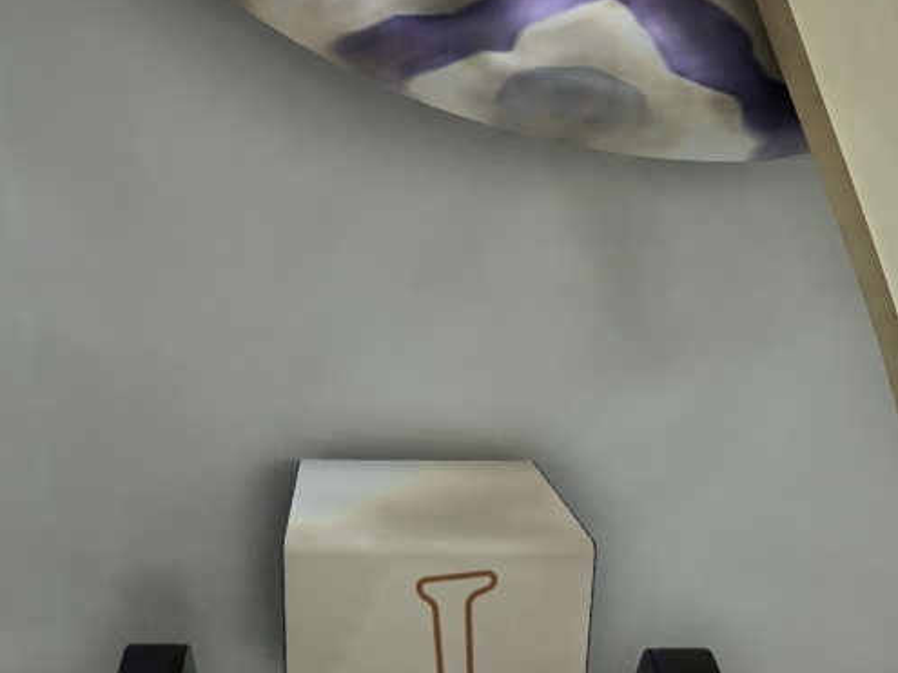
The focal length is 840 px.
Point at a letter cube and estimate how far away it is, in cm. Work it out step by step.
Position in the image: (450, 646)
Edges: (283, 633), (591, 633)
Size in the image = 591 - 283 = 308 px
Actual size ≈ 3.0 cm
Depth = focal length × actual size / size in the image = 840 × 3.0 / 308 = 8.2 cm
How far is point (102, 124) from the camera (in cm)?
9.9
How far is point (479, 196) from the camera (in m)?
0.102
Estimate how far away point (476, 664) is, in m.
0.084
